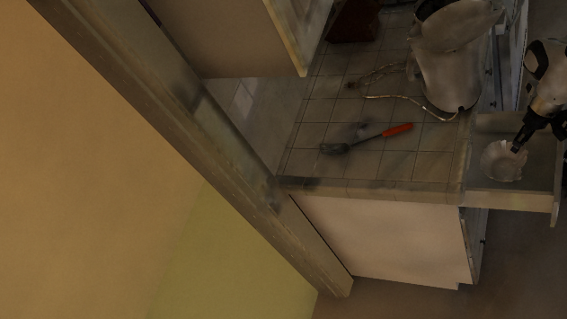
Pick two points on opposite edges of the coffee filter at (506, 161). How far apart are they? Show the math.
Real size: about 13.0 cm
Endpoints: (480, 157), (524, 164)
Apparent size = sqrt((524 - 480)^2 + (164 - 157)^2) = 45 px
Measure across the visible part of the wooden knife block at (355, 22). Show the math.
Real size: about 18.9 cm
Endpoints: (329, 22), (379, 22)
Apparent size = 379 - 329 = 50 px
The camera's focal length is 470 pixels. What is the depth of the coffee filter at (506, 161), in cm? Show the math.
Depth = focal length * real size / apparent size = 470 * 13.0 / 45 = 135.8 cm
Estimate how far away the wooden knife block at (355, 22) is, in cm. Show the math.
Depth = focal length * real size / apparent size = 470 * 18.9 / 50 = 177.7 cm
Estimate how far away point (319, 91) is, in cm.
174.6
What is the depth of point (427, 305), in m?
2.171
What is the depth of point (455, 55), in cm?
127.2
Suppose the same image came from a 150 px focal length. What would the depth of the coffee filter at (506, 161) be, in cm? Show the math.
Depth = focal length * real size / apparent size = 150 * 13.0 / 45 = 43.3 cm
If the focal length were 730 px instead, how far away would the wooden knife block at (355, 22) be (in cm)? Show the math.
Depth = focal length * real size / apparent size = 730 * 18.9 / 50 = 275.9 cm
